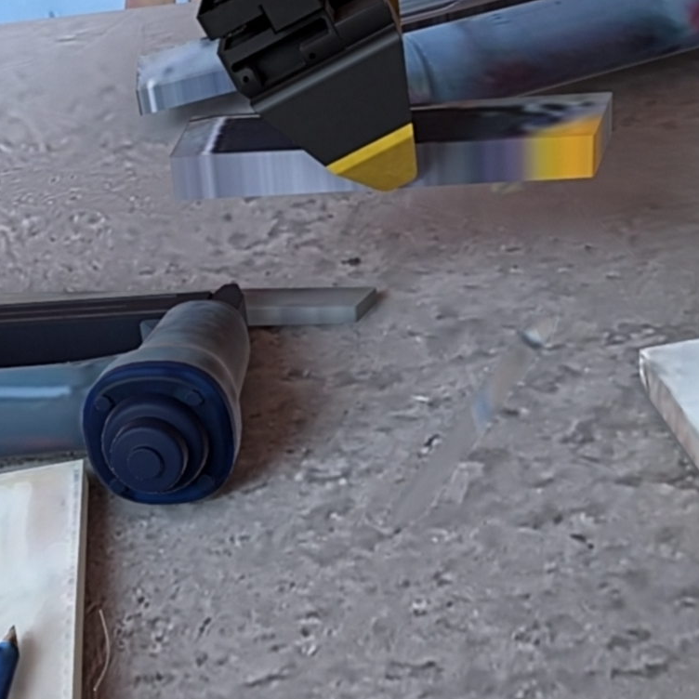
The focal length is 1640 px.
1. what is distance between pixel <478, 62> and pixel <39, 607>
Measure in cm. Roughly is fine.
~45 centimeters
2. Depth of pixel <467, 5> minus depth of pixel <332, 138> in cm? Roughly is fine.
~38 centimeters
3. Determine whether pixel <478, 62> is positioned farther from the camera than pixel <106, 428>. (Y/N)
Y
